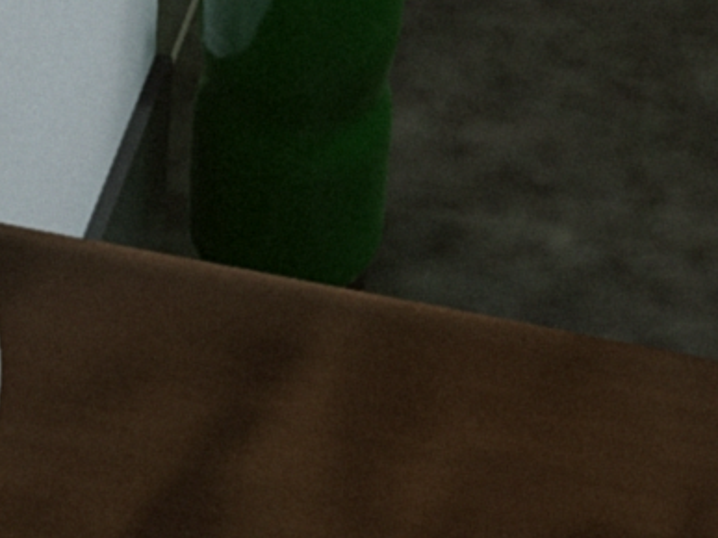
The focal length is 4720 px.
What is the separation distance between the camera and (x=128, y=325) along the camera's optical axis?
117.5 centimetres

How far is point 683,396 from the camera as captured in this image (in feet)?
3.84

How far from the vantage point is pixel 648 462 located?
1151mm

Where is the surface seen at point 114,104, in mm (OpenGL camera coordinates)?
(-119, 79, -2284)

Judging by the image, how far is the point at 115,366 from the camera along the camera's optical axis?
1.16m

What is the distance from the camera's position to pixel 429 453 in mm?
1148

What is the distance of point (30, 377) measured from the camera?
1159 millimetres

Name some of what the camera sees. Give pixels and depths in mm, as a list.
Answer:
- green bottle [297, 39]: 2288 mm

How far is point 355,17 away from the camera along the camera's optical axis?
2.29 meters

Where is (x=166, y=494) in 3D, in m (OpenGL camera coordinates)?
(-0.046, -0.054, -1.131)

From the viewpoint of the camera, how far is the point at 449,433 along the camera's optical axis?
3.785 ft
